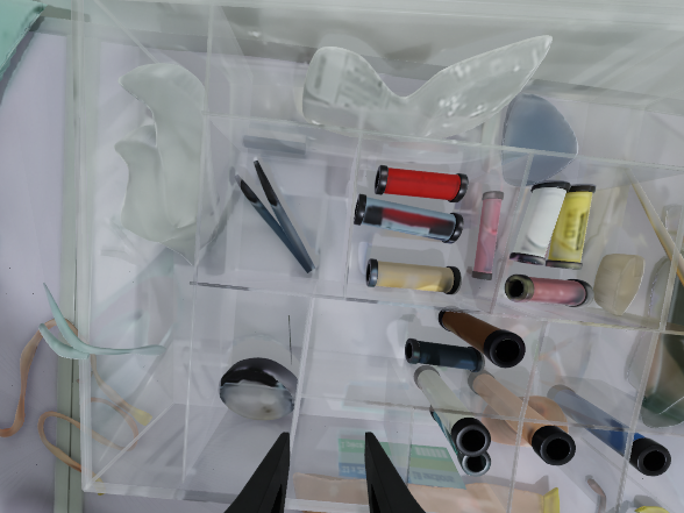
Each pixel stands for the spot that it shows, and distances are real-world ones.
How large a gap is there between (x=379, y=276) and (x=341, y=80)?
0.352 ft

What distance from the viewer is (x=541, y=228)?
0.488 feet

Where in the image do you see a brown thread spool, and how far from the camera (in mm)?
[486, 336], 117 mm

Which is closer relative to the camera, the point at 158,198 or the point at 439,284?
the point at 158,198

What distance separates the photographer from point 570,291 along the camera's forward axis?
0.15 metres

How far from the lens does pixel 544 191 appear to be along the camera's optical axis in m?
0.15

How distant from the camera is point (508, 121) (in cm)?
14.6

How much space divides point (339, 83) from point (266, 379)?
0.18 metres

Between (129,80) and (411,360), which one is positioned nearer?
(129,80)

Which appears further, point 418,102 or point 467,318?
point 467,318

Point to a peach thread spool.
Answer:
[562, 449]

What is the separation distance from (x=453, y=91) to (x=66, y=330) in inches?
8.63

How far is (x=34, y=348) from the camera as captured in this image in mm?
149

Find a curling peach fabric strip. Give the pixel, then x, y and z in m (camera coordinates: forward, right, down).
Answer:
(30, 350), at (0.148, -0.234, 0.070)

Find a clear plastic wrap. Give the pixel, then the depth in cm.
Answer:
(336, 85), 11.0 cm

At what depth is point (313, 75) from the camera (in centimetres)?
10.8

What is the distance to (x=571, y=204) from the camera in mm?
152

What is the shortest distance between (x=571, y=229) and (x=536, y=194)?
0.102 ft

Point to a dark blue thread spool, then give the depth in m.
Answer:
(442, 355), 0.151 m

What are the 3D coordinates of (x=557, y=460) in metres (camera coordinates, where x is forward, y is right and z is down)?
(0.116, 0.107, 0.103)

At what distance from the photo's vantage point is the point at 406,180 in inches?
5.54

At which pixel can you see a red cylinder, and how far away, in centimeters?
(420, 183), 14.2 centimeters

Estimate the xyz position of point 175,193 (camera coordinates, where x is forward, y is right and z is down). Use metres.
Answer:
(0.112, -0.091, -0.034)
